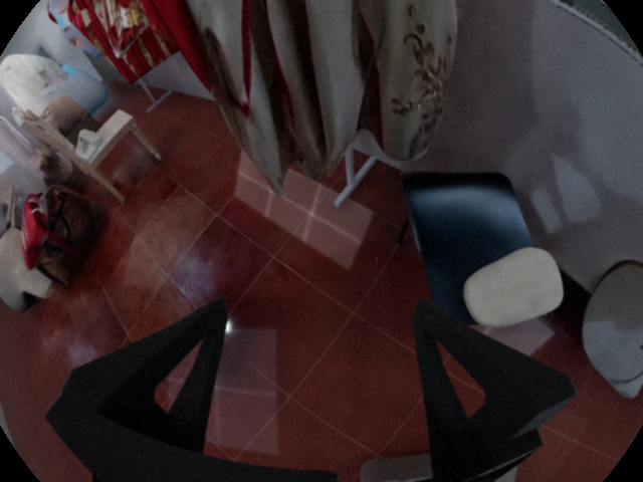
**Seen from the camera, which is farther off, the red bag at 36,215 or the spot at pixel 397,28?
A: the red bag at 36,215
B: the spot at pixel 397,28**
A

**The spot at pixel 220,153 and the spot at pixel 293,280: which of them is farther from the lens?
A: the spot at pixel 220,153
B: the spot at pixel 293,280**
A

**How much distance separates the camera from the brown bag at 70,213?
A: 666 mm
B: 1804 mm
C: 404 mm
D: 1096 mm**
D

